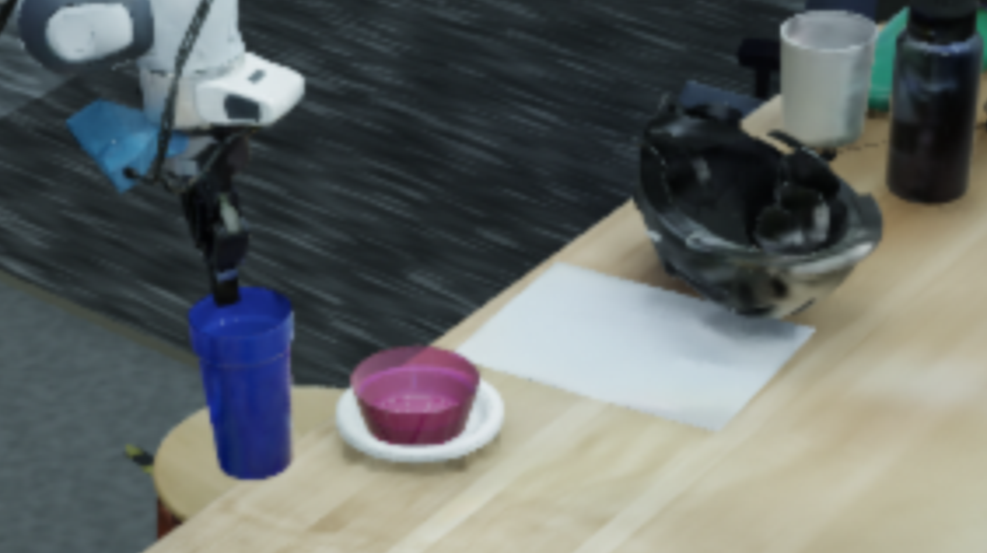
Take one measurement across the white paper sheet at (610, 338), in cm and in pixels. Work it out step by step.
Actual size ~ 28.0 cm
Endpoints: (501, 310), (769, 381)
Size in pixels = sqrt((769 - 501)**2 + (381 - 310)**2) = 277 px
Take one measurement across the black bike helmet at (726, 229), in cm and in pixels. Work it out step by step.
Actual size ~ 17.3 cm
Endpoints: (689, 286), (789, 136)
Size in pixels = sqrt((789 - 689)**2 + (286 - 136)**2) = 180 px
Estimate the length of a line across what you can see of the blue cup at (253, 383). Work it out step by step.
Actual size ~ 7.4 cm
Endpoints: (203, 383), (290, 383)
Size in pixels = 290 - 203 = 87 px
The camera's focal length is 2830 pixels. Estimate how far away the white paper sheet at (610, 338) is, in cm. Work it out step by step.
Distance from the camera = focal length * actual size / size in pixels = 2830 * 28.0 / 277 = 286.1 cm
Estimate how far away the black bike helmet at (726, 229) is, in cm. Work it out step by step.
Distance from the camera = focal length * actual size / size in pixels = 2830 * 17.3 / 180 = 272.0 cm
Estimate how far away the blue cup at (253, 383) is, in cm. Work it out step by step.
Distance from the camera = focal length * actual size / size in pixels = 2830 * 7.4 / 87 = 240.7 cm
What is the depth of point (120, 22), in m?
2.256
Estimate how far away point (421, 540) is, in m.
2.497
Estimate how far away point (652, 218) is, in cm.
274.5
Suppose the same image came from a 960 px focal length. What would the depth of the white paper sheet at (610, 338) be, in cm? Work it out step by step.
Distance from the camera = focal length * actual size / size in pixels = 960 * 28.0 / 277 = 97.0 cm
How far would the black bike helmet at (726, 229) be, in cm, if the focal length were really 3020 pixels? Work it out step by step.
Distance from the camera = focal length * actual size / size in pixels = 3020 * 17.3 / 180 = 290.3 cm
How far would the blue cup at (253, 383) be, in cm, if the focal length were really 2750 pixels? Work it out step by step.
Distance from the camera = focal length * actual size / size in pixels = 2750 * 7.4 / 87 = 233.9 cm
